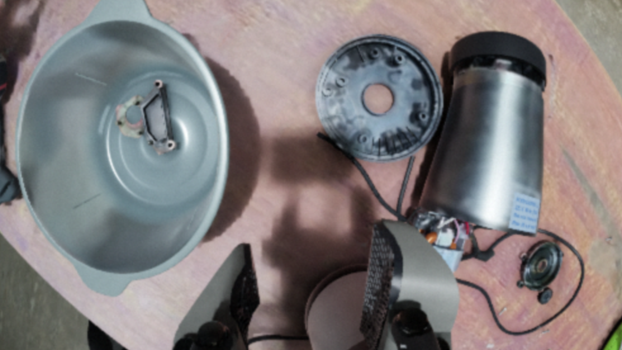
| the black gearbox cover at column 539, row 279 forward offset from fingertips along the approach axis (inches) | 3.6 |
| the large bowl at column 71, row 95 sideways distance from gripper (inches) | 7.6 left |
| the black gearbox cover at column 539, row 279 left or right of hand | right |
| the point at column 485, row 296 distance (gripper tips) (inches) | 10.3 |
| axial distance tip to the large bowl (inches) | 4.9 |
| jaw tip to the point at column 351, row 288 distance (inches) | 5.2 |
| the point at column 33, row 23 lateral side vs the fingertips | left |
| fingertip approach distance the point at column 33, row 23 (inches) | 8.5 |
